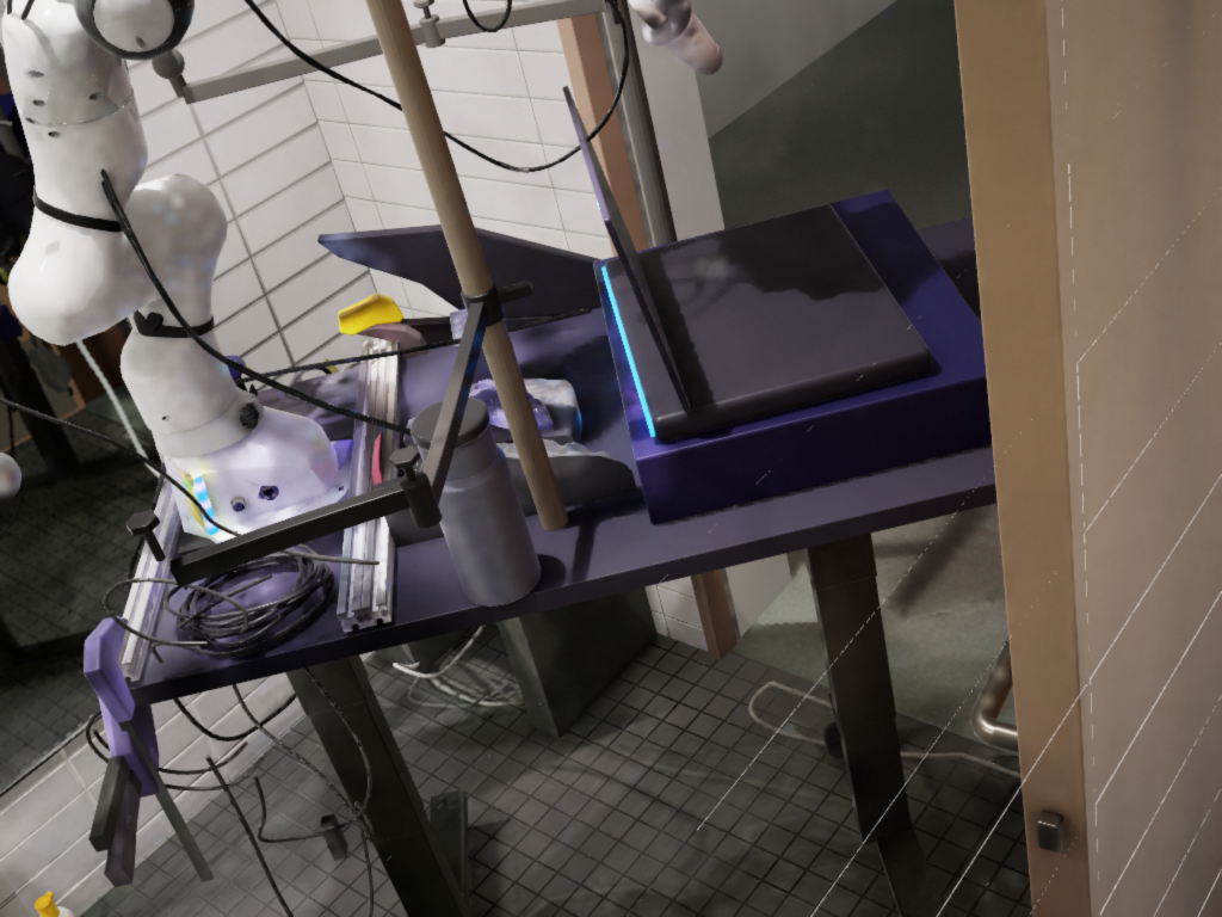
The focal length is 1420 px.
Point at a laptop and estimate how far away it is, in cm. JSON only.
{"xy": [822, 297], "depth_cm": 159.3}
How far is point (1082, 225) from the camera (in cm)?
78.4
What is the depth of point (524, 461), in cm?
150.0
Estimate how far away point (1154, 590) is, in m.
1.09
